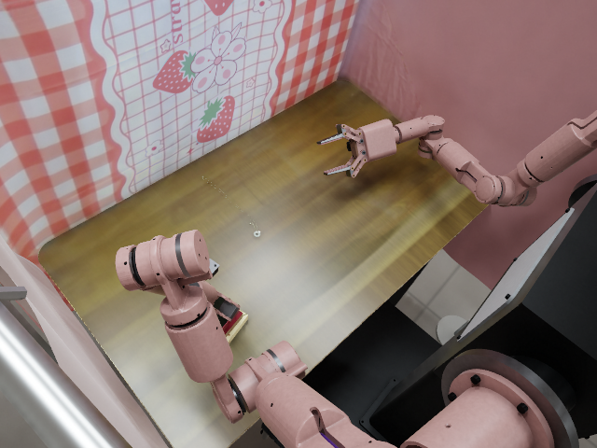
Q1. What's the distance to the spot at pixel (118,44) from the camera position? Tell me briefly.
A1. Approximately 81.1 cm.

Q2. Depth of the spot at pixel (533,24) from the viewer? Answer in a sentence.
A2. I'd say 103.5 cm.

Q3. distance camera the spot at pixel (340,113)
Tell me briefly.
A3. Around 143.4 cm.

